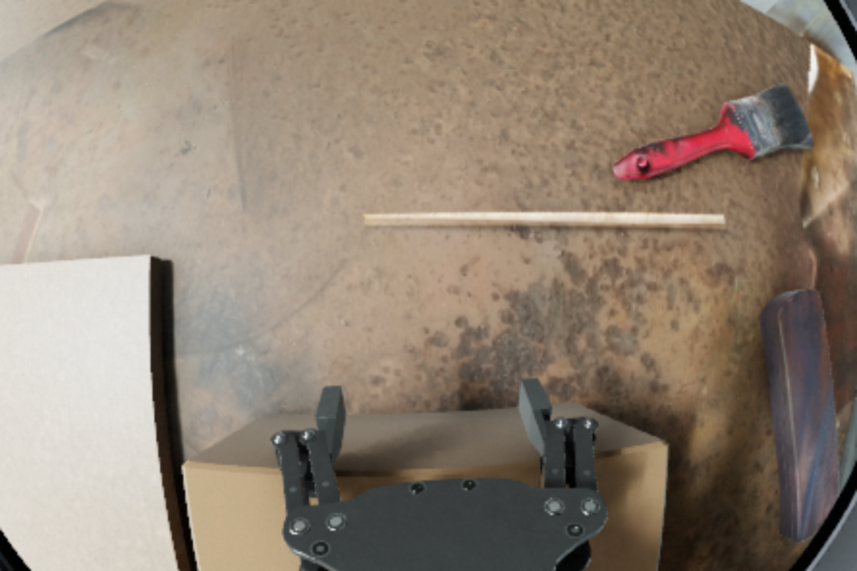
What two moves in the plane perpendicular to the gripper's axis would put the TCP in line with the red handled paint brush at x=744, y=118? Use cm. right 25.6 centimeters, then up 11.3 centimeters
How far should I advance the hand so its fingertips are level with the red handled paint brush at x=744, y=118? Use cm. 15.7 centimeters
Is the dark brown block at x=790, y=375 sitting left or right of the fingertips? right
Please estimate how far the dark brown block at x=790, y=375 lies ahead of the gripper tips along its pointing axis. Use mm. 50 millimeters
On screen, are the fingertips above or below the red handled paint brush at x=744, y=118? below
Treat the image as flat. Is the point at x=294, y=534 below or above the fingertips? below
